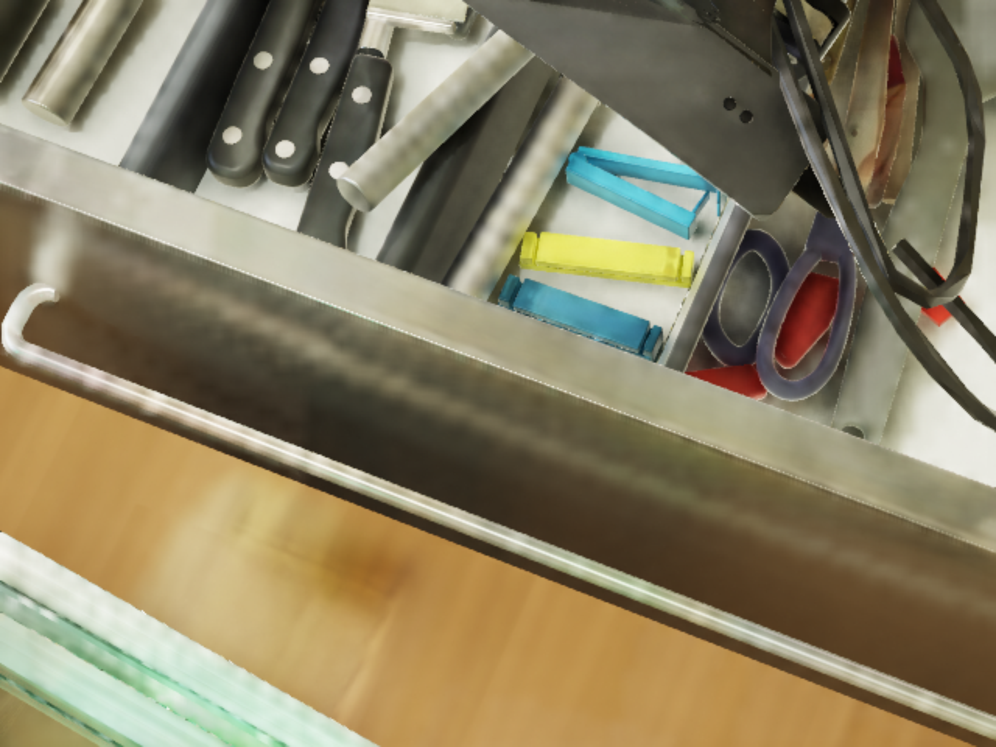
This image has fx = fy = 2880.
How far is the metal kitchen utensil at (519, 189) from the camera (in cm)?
106.4
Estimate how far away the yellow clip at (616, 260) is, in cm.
108.2
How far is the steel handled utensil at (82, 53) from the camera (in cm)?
110.8
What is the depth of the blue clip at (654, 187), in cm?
110.6
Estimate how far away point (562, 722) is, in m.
1.749
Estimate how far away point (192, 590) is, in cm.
180.3
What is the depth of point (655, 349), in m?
1.057
